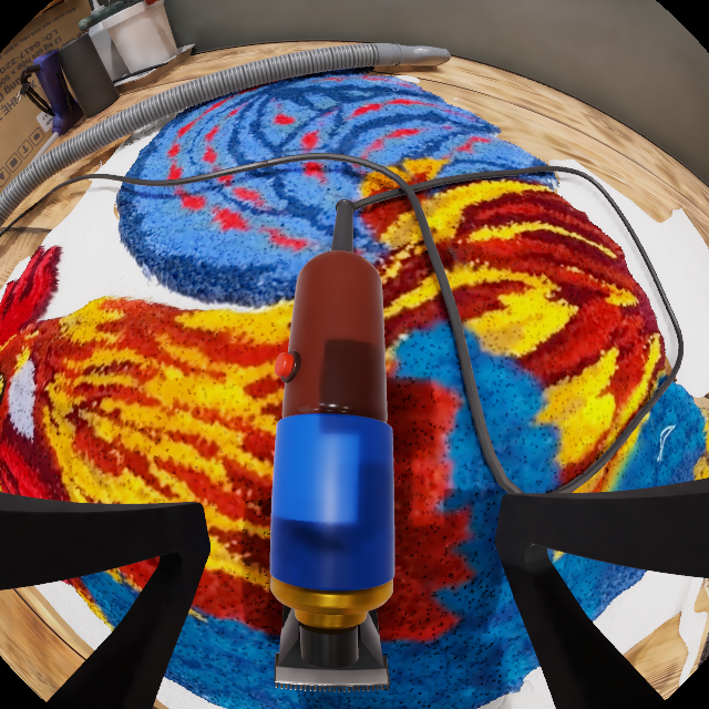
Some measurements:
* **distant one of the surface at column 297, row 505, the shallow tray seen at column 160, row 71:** the shallow tray seen at column 160, row 71
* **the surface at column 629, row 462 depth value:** 141 millimetres
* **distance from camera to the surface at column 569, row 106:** 305 millimetres
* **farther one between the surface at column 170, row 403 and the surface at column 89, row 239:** the surface at column 89, row 239
